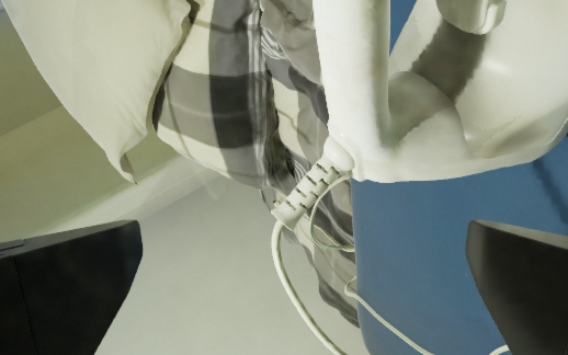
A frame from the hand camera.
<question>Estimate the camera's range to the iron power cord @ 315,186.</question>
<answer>10.6 inches</answer>
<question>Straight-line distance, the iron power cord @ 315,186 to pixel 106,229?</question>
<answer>5.9 inches</answer>
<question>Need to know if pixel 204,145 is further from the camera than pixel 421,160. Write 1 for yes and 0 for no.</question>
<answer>1</answer>
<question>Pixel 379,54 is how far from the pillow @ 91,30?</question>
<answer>29.8 inches</answer>
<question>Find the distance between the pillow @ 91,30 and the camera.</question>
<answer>34.5 inches</answer>
